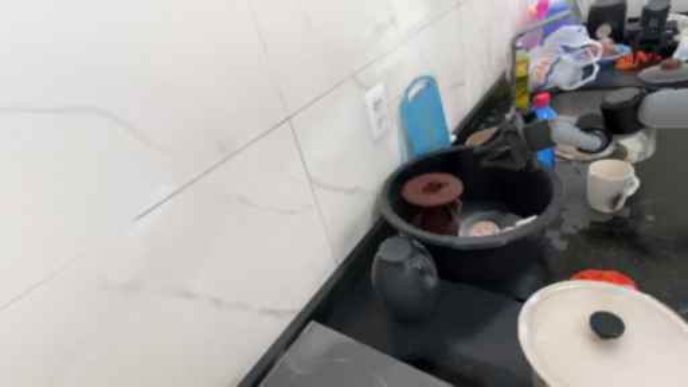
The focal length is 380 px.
Distance (the white plastic bag near 563,73, the reddish-brown funnel-shaped container near 438,211): 99 cm
sensor-to-reddish-brown funnel-shaped container near 438,211 distance: 84 cm
nearer to lens (the blue cutting board near 426,109 / the white plastic bag near 563,73): the blue cutting board
camera range to the dark grey jug near 405,284: 67 cm
the spot at pixel 397,261 vs the spot at pixel 569,113 closest: the spot at pixel 397,261
